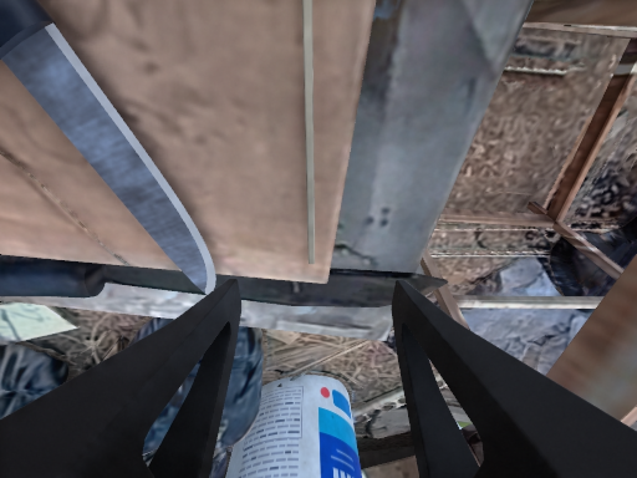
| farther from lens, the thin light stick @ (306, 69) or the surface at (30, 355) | the surface at (30, 355) |
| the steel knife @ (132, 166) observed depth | 14.3cm |
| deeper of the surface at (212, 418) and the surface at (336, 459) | the surface at (336, 459) |
